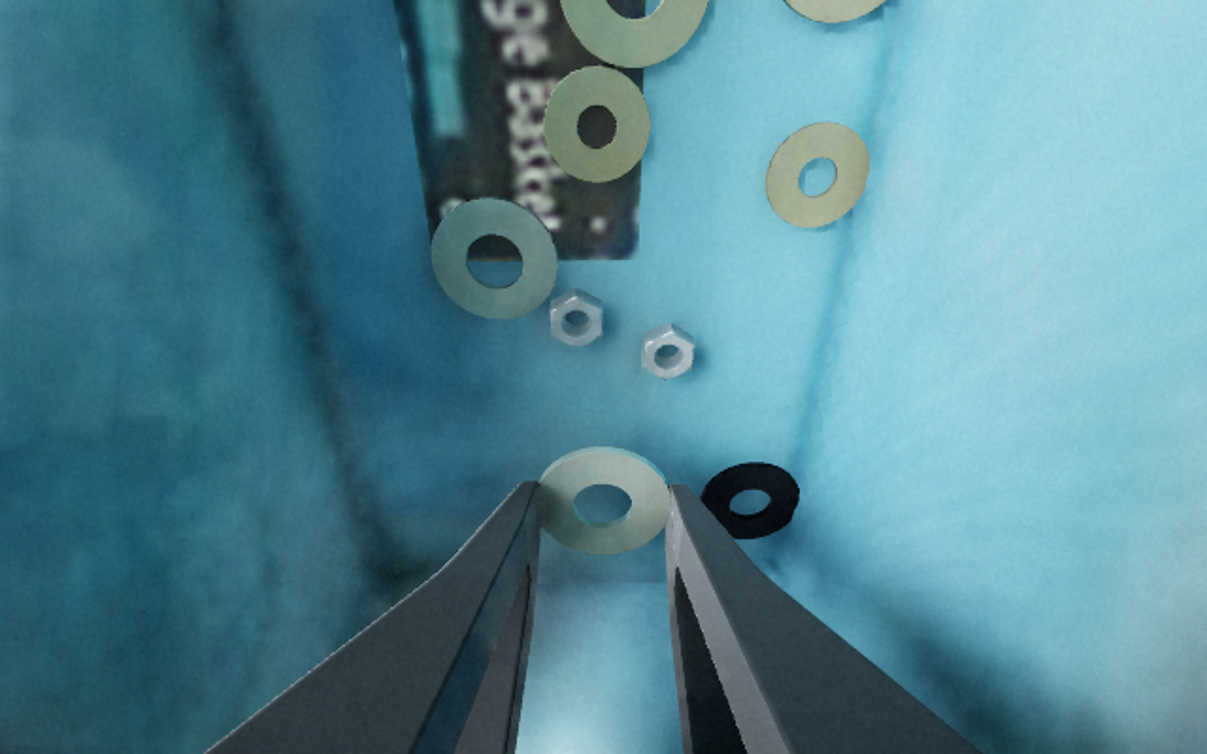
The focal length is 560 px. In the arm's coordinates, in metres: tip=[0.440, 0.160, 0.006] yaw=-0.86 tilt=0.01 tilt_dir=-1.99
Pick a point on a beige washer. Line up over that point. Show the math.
Beige washer: at (608, 34)
Where the gripper would land: (603, 432)
Gap right in the image ≈ -0.001 m
Gap up in the image ≈ 0.077 m
Image right, in the arm's axes = (cos(yaw), sin(yaw)) = (cos(-0.86), sin(-0.86)) = (0.652, -0.758)
Image up, in the arm's axes = (-sin(yaw), cos(yaw)) = (0.758, 0.652)
Move = gap right · image right + gap up · image up = -0.001 · (0.652, -0.758) + 0.077 · (0.758, 0.652) = (0.058, 0.051) m
Goal = tip + move = (0.440, 0.160) + (0.058, 0.051) = (0.498, 0.211) m
Distance to move = √(0.058² + 0.051²) = 0.077 m
Lined up to begin with (within 0.02 m)? 0.077 ≥ 0.02, so no
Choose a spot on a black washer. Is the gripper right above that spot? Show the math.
Black washer: at (711, 494)
Where the gripper would land: (603, 432)
Gap right in the image ≈ 0.026 m
Gap up in the image ≈ -0.017 m
Image right, in the arm's axes = (cos(yaw), sin(yaw)) = (cos(-0.86), sin(-0.86)) = (0.652, -0.758)
Image up, in the arm's axes = (-sin(yaw), cos(yaw)) = (0.758, 0.652)
Move = gap right · image right + gap up · image up = 0.026 · (0.652, -0.758) + (-0.017) · (0.758, 0.652) = (0.004, -0.031) m
Goal = tip + move = (0.440, 0.160) + (0.004, -0.031) = (0.444, 0.129) m
Distance to move = √(0.004² + (-0.031)²) = 0.031 m
Lined up (within 0.02 m)? 0.031 ≥ 0.02, so no
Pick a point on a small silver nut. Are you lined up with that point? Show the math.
Small silver nut: at (595, 323)
Where the gripper would land: (603, 432)
Gap right in the image ≈ -0.002 m
Gap up in the image ≈ 0.030 m
Image right, in the arm's axes = (cos(yaw), sin(yaw)) = (cos(-0.86), sin(-0.86)) = (0.652, -0.758)
Image up, in the arm's axes = (-sin(yaw), cos(yaw)) = (0.758, 0.652)
Move = gap right · image right + gap up · image up = -0.002 · (0.652, -0.758) + 0.030 · (0.758, 0.652) = (0.021, 0.021) m
Goal = tip + move = (0.440, 0.160) + (0.021, 0.021) = (0.461, 0.181) m
Distance to move = √(0.021² + 0.021²) = 0.030 m
Lined up (within 0.02 m)? 0.030 ≥ 0.02, so no
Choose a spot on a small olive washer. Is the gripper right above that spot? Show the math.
Small olive washer: at (593, 164)
Where the gripper would land: (603, 432)
Gap right in the image ≈ -0.003 m
Gap up in the image ≈ 0.058 m
Image right, in the arm's axes = (cos(yaw), sin(yaw)) = (cos(-0.86), sin(-0.86)) = (0.652, -0.758)
Image up, in the arm's axes = (-sin(yaw), cos(yaw)) = (0.758, 0.652)
Move = gap right · image right + gap up · image up = -0.003 · (0.652, -0.758) + 0.058 · (0.758, 0.652) = (0.042, 0.040) m
Goal = tip + move = (0.440, 0.160) + (0.042, 0.040) = (0.482, 0.200) m
Distance to move = √(0.042² + 0.040²) = 0.058 m
Lined up (within 0.02 m)? 0.058 ≥ 0.02, so no
